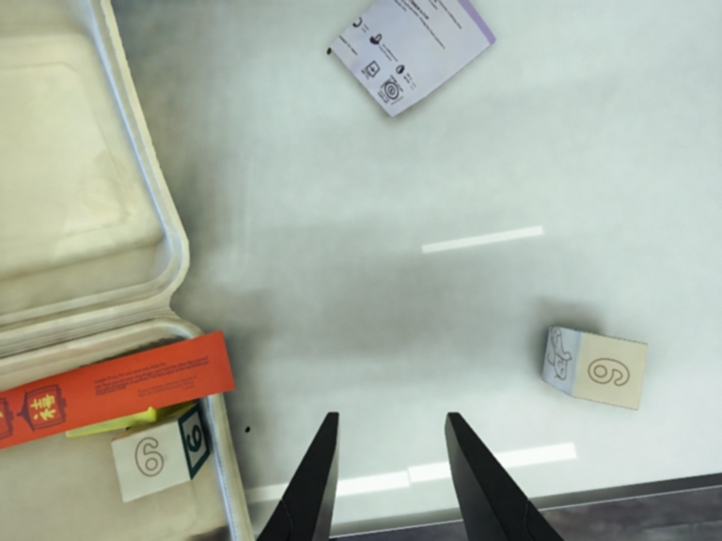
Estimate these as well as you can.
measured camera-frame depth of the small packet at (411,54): 7.5 in.
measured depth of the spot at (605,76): 7.4 in.
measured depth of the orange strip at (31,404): 6.4 in.
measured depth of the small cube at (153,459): 6.1 in.
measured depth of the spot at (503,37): 7.6 in.
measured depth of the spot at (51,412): 6.4 in.
